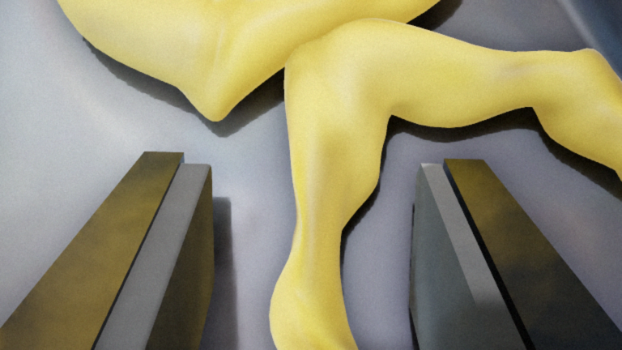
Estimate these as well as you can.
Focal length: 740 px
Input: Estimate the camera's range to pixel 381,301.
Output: roughly 8.3 centimeters
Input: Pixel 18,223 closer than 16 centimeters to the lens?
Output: yep
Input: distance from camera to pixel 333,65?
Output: roughly 7.7 centimeters
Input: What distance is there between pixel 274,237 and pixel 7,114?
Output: roughly 3.5 centimeters
